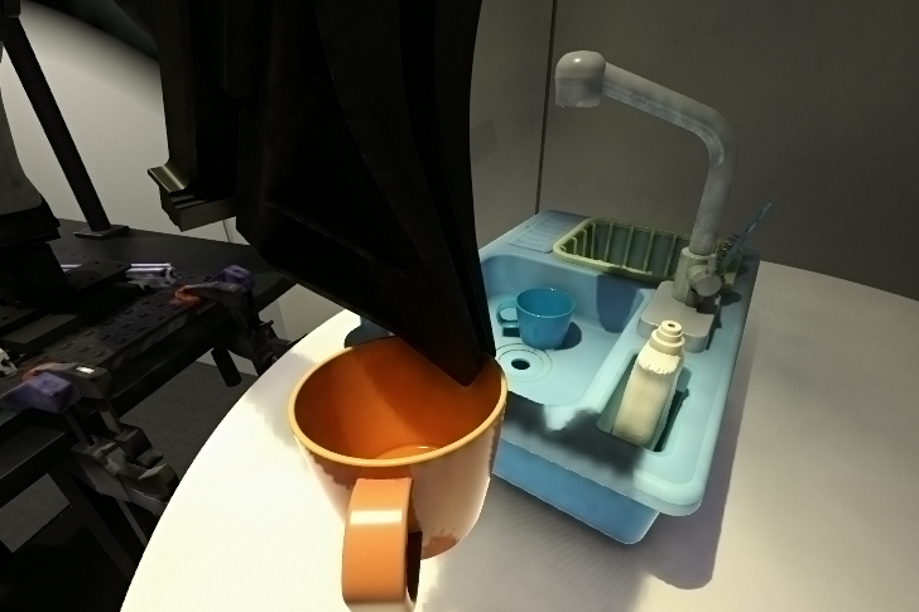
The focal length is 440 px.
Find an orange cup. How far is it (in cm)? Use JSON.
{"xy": [366, 462], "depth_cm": 9.4}
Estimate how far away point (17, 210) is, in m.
0.451
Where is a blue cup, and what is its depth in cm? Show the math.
Location: (539, 321)
Edge pixels: (501, 302), (567, 327)
Apparent size = sqrt((567 - 501)^2 + (327 - 302)^2) = 71 px
True size ≈ 7.0 cm
Depth = focal length * true size / apparent size = 440 * 7.0 / 71 = 43.4 cm
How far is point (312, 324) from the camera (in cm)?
179.1
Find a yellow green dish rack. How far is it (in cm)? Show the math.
Location: (678, 235)
Edge pixels: (561, 237), (671, 258)
Apparent size = sqrt((671 - 561)^2 + (258 - 237)^2) = 112 px
True size ≈ 14.0 cm
Depth = focal length * true size / apparent size = 440 * 14.0 / 112 = 55.0 cm
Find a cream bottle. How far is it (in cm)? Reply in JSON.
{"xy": [643, 381], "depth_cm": 26.5}
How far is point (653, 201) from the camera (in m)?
1.019
